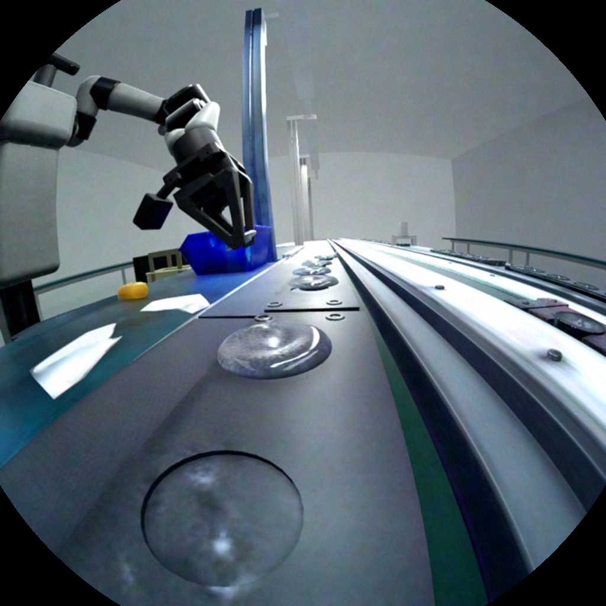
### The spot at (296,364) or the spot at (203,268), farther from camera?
the spot at (203,268)

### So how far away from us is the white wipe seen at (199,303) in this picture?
roughly 0.223m

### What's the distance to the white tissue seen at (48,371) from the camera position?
roughly 0.084m

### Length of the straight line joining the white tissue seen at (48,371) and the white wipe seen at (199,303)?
roughly 0.154m

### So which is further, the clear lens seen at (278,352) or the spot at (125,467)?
the clear lens seen at (278,352)

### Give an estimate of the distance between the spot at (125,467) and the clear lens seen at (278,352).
roughly 0.051m

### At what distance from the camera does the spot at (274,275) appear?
roughly 0.279m

